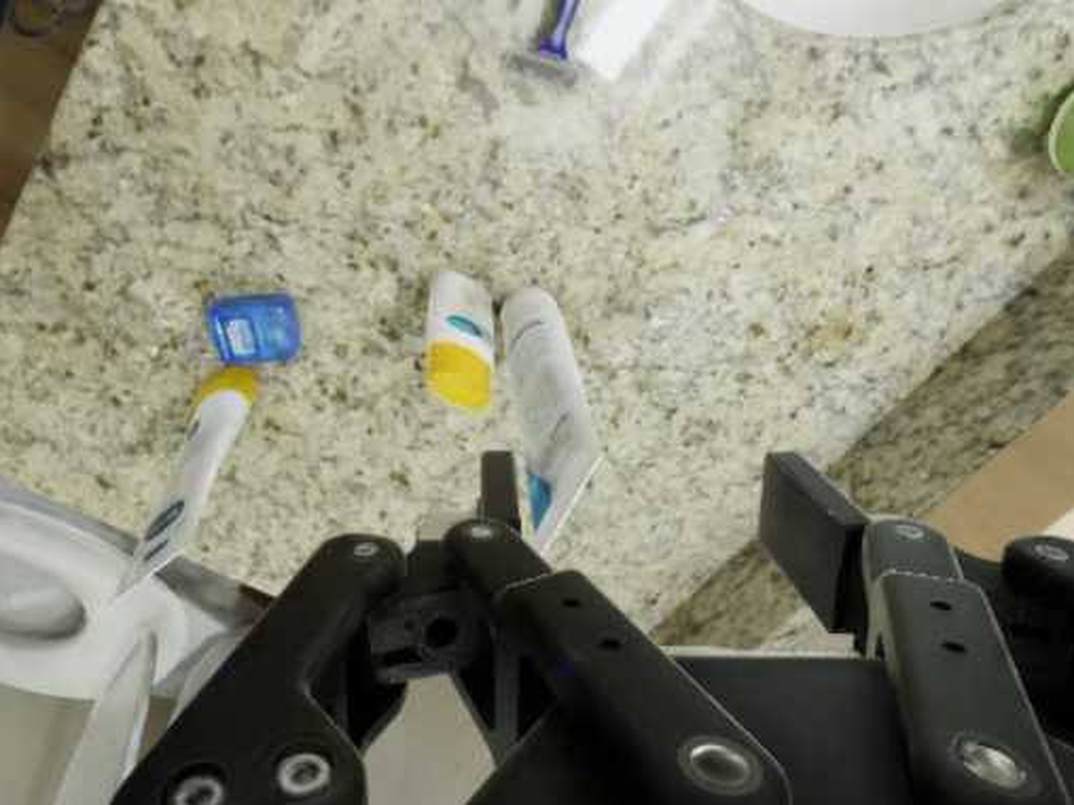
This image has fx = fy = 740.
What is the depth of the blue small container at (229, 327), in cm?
44.9
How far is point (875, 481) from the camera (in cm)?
49.9
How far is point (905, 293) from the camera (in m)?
0.477
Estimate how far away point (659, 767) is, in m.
0.068
